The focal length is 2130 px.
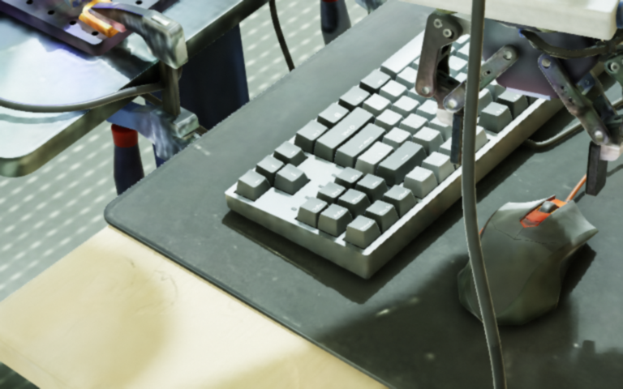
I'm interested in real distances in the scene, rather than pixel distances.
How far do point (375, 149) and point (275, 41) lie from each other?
1.462m

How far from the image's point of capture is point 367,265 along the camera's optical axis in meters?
1.421

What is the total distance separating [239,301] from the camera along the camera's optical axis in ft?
4.700

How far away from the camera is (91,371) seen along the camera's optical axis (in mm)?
1393

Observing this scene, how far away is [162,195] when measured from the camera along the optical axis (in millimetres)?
1519

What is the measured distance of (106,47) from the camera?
1710 mm

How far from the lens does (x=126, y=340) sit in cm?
141.3

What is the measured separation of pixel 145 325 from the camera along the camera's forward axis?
4.667 feet

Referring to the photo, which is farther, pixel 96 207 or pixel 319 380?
pixel 96 207

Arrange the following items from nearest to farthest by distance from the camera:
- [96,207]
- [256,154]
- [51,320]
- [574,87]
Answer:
[574,87], [51,320], [256,154], [96,207]

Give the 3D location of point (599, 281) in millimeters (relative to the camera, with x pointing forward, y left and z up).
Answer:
(1414, -191, -58)

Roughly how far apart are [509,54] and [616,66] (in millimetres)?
68

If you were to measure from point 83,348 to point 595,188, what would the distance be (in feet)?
1.158

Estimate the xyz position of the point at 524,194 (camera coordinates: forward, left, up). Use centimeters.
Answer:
(148.7, -14.9, 0.0)

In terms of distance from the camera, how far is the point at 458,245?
145.3 cm

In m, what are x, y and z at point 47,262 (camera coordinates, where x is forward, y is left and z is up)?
(2.626, 0.325, -0.083)

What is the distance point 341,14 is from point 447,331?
0.611 metres

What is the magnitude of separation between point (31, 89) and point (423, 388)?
0.486 metres

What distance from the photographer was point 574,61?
1316 mm

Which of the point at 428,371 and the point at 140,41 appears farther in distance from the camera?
the point at 140,41

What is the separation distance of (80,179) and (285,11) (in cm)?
43.0

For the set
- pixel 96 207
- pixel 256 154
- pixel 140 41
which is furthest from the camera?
pixel 96 207

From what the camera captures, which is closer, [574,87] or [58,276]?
[574,87]
